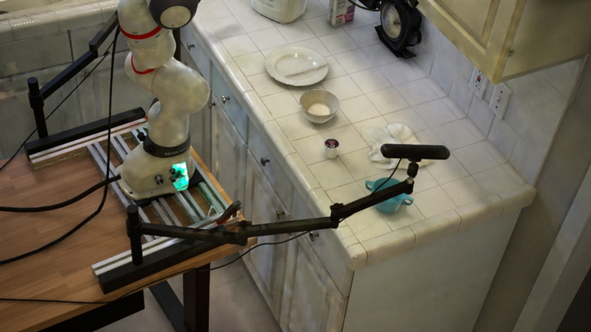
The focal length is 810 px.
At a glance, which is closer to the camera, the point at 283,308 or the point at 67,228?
the point at 67,228

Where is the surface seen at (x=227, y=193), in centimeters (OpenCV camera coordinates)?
(-26.1, 10.8, 311.5)

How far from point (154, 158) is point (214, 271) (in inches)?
44.16

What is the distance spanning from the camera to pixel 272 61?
2.71 m

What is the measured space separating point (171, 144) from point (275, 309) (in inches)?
38.99

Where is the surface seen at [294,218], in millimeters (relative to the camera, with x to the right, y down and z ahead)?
(-3, 163, 2520)

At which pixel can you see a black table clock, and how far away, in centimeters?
[404,21], 269.1 centimeters

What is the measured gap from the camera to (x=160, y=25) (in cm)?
180.0

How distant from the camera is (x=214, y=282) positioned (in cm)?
321.2

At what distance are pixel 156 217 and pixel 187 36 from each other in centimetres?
99.6

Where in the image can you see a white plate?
(283,66)

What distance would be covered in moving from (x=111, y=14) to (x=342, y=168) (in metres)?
1.10

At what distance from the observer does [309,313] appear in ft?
8.66

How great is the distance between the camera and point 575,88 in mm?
2140

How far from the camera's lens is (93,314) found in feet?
7.77

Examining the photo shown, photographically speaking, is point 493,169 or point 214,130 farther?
point 214,130

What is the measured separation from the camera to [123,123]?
8.148 ft

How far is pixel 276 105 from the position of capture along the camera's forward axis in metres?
2.58

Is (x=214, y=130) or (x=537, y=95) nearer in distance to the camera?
(x=537, y=95)
